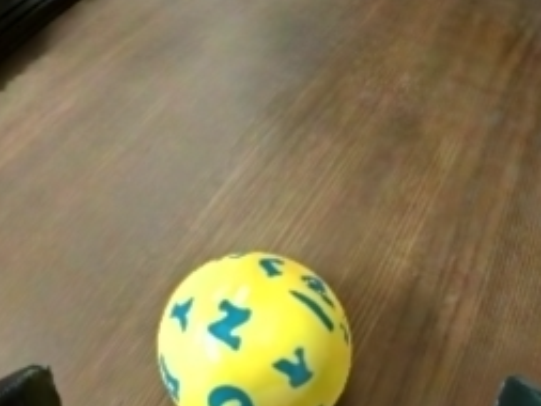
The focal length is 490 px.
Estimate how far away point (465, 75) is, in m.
0.28
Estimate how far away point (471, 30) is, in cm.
31.4
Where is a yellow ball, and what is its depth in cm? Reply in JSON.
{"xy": [272, 334], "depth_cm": 13.1}
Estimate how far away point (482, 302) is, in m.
0.20
